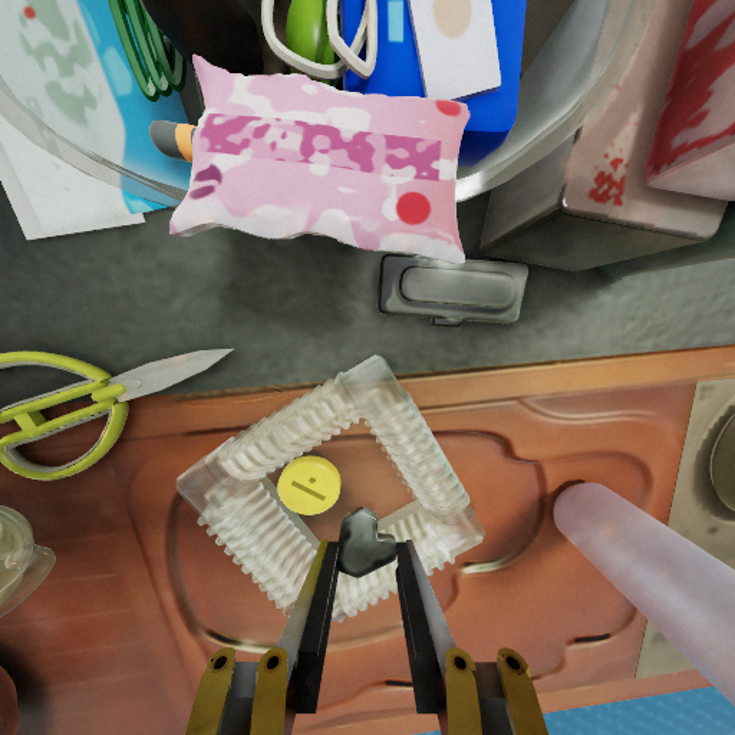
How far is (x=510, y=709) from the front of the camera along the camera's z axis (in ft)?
0.219

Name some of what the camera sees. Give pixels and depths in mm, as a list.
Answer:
- pink snack bag [369, 180]: 70 mm
- dark grey heart-shaped block [355, 536]: 150 mm
- yellow-green handled scissors [98, 385]: 158 mm
- yellow round disc [300, 493]: 168 mm
- drink can [655, 562]: 143 mm
- white cable [295, 59]: 74 mm

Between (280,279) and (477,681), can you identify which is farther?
(280,279)

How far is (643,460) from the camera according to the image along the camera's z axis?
0.684ft

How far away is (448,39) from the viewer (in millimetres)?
78

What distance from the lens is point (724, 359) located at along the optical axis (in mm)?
193

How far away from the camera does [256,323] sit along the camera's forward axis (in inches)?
6.50

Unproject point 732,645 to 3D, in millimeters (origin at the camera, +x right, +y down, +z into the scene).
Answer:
(179, 136, 111)

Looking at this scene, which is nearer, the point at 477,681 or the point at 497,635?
the point at 477,681

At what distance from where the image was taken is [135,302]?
0.158m

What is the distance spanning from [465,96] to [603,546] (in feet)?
0.923

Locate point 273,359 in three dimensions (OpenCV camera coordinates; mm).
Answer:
(-71, -6, 171)

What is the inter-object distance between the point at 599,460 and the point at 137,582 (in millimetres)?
434

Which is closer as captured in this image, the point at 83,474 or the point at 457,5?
the point at 457,5

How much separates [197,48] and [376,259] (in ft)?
0.371

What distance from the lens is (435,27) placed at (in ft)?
0.254

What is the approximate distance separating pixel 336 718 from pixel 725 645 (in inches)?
14.08

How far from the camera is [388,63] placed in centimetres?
8.0
